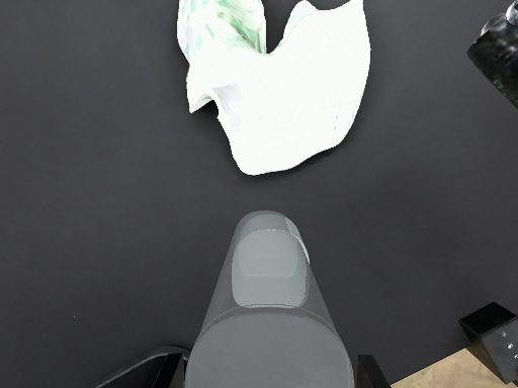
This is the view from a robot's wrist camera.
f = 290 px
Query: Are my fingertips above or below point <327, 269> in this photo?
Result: below
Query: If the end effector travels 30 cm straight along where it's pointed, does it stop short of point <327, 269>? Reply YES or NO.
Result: NO
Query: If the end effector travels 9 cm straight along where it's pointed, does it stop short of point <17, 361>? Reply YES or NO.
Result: YES
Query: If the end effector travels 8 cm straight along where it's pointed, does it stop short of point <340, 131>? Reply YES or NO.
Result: YES
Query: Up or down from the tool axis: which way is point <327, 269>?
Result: down
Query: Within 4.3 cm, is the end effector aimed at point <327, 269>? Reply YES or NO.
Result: NO
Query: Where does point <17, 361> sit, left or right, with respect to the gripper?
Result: left
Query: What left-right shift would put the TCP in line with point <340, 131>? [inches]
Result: right by 3.0 in
